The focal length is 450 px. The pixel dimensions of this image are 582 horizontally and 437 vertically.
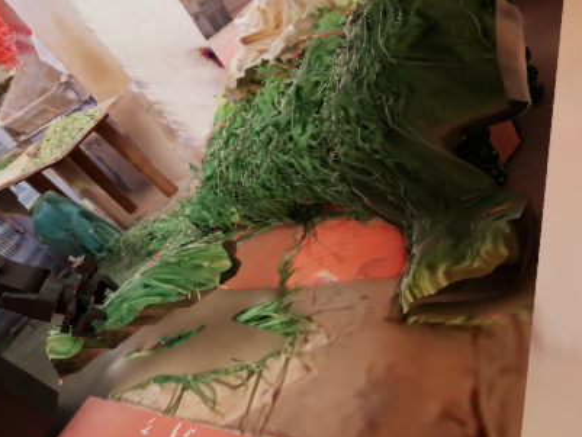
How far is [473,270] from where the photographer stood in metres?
0.549

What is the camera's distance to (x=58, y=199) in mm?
1507

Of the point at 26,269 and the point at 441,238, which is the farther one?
the point at 26,269

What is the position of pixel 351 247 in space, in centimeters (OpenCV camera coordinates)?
(11.8, 5.5, 84.2)

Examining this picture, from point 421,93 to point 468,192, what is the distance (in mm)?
164

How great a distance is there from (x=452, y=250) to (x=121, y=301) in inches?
22.46

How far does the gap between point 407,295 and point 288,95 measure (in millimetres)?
537

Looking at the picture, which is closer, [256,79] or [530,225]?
[530,225]

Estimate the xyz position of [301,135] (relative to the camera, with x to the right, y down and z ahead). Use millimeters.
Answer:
(24, -162, 887)

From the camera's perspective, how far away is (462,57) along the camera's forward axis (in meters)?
0.618

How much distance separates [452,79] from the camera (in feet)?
2.057

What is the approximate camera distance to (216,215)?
1.191m

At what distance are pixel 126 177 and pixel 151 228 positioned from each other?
718 mm

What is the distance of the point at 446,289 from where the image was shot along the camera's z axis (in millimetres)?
559

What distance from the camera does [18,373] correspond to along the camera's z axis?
95.8 centimetres

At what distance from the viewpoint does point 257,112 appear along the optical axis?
42.68 inches

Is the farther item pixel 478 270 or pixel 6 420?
pixel 6 420
